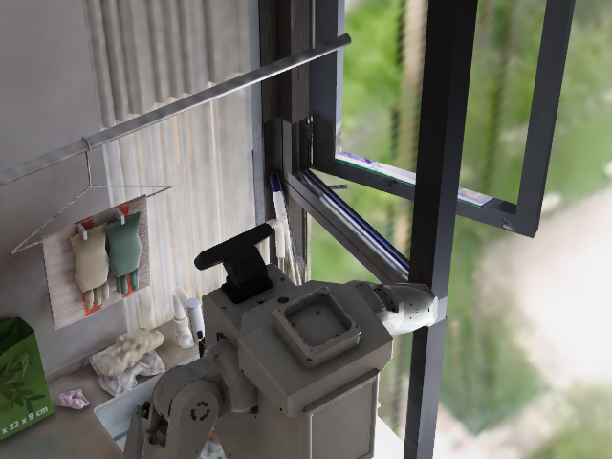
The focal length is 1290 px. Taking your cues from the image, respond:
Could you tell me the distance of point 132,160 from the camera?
335.7 centimetres

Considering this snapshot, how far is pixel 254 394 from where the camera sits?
104.67 inches

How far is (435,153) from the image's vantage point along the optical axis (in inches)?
123.36

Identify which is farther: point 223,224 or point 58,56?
point 223,224

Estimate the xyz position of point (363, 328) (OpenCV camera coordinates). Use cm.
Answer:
(11.4, 19.5, 254.9)

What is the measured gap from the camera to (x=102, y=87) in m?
3.156

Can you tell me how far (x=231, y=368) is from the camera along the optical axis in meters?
2.636

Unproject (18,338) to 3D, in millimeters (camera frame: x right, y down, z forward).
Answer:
(-759, 287, 3418)

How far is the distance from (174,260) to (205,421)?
3.665 feet

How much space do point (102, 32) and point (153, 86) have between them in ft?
0.827

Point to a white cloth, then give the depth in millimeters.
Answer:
(126, 382), 3582 millimeters

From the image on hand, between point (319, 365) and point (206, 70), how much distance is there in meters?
1.135

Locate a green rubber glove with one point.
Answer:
(122, 250)

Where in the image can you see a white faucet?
[193, 308]

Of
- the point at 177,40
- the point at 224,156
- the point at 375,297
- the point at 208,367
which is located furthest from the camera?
the point at 224,156

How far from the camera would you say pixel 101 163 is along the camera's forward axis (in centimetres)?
326.0

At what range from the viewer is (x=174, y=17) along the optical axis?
3176 millimetres

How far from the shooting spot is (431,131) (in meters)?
3.109

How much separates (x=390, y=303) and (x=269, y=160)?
41.93 inches

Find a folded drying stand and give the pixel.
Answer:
(279, 246)

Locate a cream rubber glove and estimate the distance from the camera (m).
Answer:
(93, 267), 2.970 m

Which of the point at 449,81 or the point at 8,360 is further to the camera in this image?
the point at 8,360
